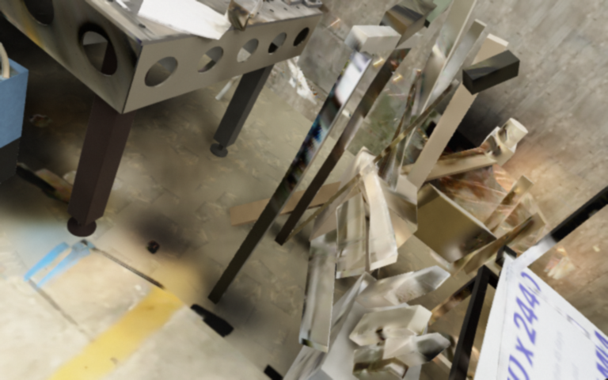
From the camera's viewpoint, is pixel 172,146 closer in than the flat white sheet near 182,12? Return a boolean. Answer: False
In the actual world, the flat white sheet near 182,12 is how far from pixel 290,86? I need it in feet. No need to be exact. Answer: 6 feet
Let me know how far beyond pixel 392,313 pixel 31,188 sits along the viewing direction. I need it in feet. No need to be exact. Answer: 1 foot
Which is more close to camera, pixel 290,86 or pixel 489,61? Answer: Pixel 489,61
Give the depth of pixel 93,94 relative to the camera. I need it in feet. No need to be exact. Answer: 6 feet
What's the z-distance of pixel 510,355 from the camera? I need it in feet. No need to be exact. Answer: 4 feet
